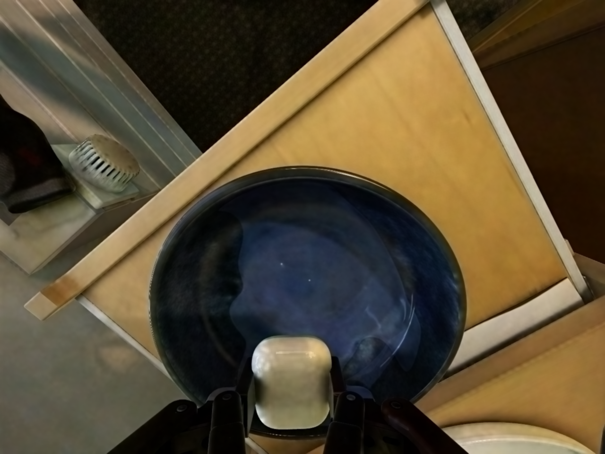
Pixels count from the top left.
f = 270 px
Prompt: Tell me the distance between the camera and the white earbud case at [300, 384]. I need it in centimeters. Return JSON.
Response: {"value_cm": 14.0}

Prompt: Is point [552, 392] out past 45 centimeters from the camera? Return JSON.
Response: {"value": false}

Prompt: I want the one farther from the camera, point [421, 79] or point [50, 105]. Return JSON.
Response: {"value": "point [50, 105]"}

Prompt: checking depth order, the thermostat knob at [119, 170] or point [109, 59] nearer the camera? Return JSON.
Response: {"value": "thermostat knob at [119, 170]"}

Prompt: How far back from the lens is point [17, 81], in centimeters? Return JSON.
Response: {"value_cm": 32.0}

